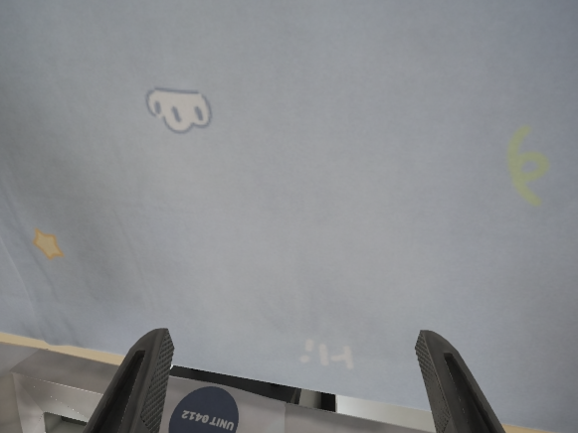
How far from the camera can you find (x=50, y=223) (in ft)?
1.437

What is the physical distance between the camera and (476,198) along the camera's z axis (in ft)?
0.991

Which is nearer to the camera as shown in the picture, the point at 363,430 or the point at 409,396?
the point at 409,396

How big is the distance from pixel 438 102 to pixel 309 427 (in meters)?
0.357

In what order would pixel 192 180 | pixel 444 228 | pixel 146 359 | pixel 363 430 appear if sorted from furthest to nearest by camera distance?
pixel 363 430 → pixel 192 180 → pixel 444 228 → pixel 146 359

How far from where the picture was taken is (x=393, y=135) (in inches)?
11.65

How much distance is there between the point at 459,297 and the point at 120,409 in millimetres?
300

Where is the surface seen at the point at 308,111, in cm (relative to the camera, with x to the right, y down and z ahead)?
(1.4, -7.2, 30.4)

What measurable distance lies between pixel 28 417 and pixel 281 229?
0.462 meters

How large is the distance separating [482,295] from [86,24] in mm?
357

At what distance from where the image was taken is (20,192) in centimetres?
42.6

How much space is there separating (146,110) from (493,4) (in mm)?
245

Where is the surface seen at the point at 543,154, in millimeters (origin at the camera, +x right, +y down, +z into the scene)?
(160, -39, 275)

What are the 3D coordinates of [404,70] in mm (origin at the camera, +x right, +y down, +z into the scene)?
(71, -91, 273)

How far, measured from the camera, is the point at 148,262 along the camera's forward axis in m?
0.427

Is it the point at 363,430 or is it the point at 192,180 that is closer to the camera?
the point at 192,180

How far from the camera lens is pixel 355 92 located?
0.288 metres

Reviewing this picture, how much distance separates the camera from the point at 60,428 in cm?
58.1

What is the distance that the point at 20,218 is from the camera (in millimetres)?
447

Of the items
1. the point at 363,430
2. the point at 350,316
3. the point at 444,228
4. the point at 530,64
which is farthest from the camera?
the point at 363,430

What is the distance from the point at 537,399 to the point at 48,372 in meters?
0.544

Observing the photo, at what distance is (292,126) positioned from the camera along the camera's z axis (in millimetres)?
313
